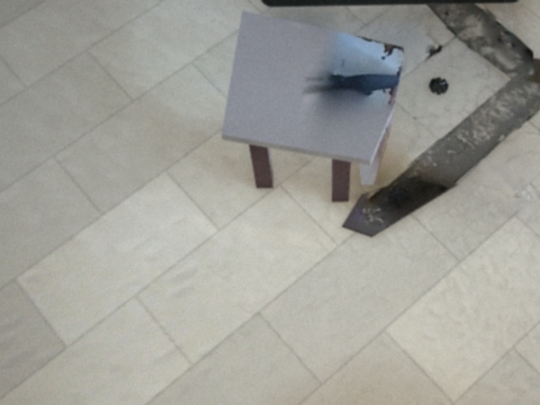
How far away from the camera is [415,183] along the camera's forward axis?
130.3 centimetres

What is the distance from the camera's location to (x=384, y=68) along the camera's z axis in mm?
1150

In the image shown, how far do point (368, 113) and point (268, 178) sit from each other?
239 mm

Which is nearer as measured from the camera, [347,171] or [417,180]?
[347,171]

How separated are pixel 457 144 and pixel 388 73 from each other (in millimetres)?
256

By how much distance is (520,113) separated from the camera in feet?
4.449

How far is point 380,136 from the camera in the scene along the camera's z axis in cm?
109.7

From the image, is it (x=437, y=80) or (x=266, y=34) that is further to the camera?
(x=437, y=80)

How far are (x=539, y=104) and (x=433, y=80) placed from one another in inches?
7.53

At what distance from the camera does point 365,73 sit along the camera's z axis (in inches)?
45.19

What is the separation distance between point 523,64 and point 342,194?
437 millimetres

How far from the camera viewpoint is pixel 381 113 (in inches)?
43.88

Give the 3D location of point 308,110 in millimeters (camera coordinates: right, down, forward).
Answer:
(56, -132, 1125)

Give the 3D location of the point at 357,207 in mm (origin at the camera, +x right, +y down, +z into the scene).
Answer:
(145, 8, 1288)

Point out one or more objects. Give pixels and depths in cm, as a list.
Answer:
- grey topped low stool [280,63]: 116.6 cm

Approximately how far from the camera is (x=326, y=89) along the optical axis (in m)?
1.139

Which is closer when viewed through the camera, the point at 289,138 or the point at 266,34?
the point at 289,138

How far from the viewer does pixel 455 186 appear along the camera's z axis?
130.2 centimetres
